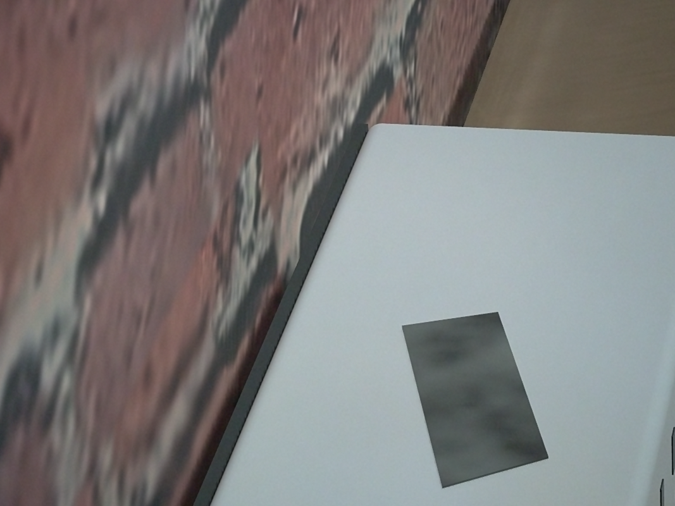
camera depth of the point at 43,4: 503 mm
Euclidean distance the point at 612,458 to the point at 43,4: 123 mm
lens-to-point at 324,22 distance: 692 mm
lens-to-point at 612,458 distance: 544 mm
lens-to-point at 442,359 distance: 573 mm
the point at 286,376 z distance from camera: 572 mm
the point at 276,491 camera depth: 542 mm
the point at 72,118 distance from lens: 522 mm
